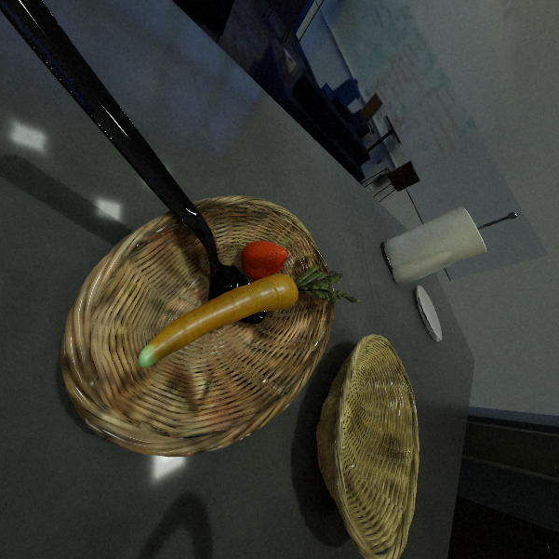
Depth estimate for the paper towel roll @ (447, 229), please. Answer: about 530 mm
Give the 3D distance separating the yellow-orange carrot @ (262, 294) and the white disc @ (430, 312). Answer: about 941 mm
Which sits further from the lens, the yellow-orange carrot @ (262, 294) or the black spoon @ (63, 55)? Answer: the yellow-orange carrot
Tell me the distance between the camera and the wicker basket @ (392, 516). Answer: about 184 mm
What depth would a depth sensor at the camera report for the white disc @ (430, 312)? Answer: about 808 mm
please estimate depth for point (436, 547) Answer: about 287 mm
